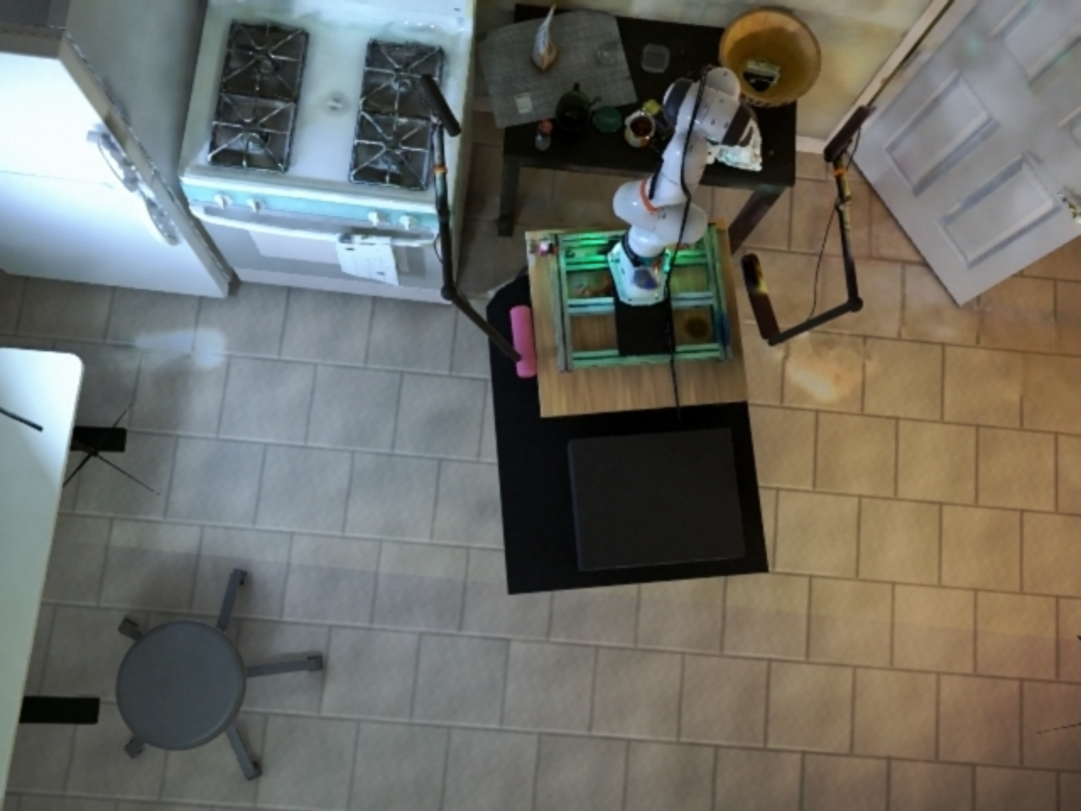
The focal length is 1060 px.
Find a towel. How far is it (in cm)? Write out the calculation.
Position in the image: (352, 252)
Opposite edges: (338, 256), (396, 261)
Size in the image = √((396 - 338)² + (261 - 256)²) = 58 px
Real size ≈ 18.6 cm
Depth = focal length × real size / size in the image = 1060 × 18.6 / 58 = 339.9 cm
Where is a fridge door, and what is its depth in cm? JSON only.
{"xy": [102, 227], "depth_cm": 312.3}
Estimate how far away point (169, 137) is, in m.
2.908
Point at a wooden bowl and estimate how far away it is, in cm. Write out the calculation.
Position in the image: (759, 29)
Opposite edges: (742, 13), (798, 97)
Size in the image = √((798 - 742)² + (97 - 13)²) = 101 px
Real size ≈ 31.1 cm
Depth = focal length × real size / size in the image = 1060 × 31.1 / 101 = 326.4 cm
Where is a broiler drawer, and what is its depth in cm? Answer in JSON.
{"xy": [350, 286], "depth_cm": 371.6}
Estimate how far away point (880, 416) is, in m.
3.917
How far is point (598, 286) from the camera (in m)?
3.160
